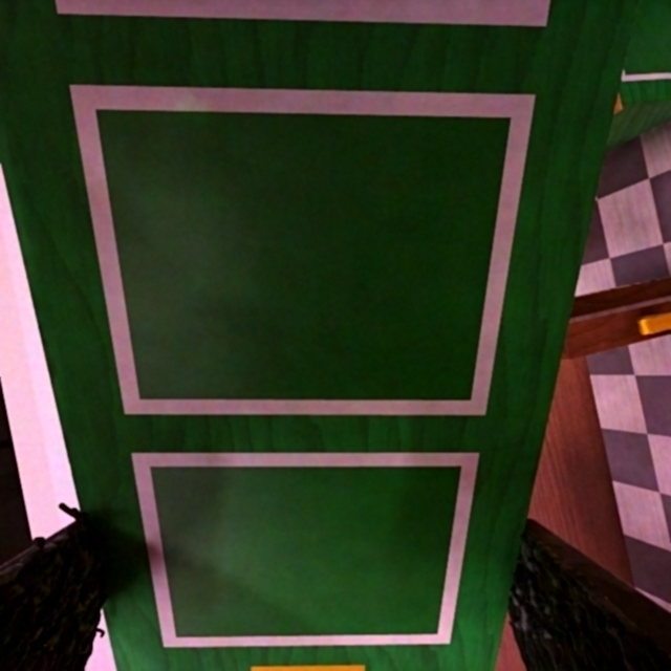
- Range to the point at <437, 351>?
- Approximately 2.9 in.
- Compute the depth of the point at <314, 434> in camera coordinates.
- I'd estimate 3.1 in.
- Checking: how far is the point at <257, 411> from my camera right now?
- Roughly 3.0 in from the viewpoint.
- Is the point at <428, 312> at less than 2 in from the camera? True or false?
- False
